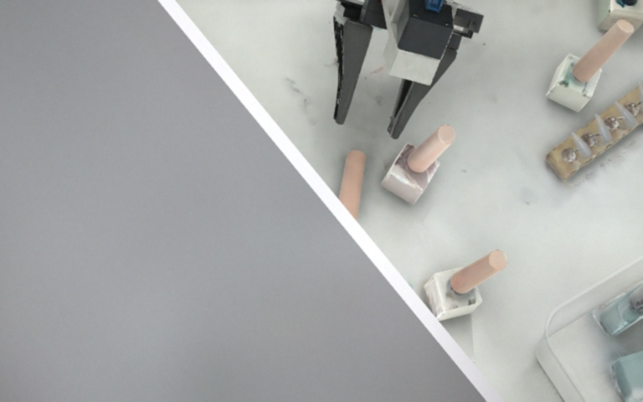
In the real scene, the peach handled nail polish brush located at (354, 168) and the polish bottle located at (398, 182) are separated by 0.03 m, point to point.
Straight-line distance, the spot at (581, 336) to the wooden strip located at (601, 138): 0.15 m.
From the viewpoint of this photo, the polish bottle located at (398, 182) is 1.27 m away.
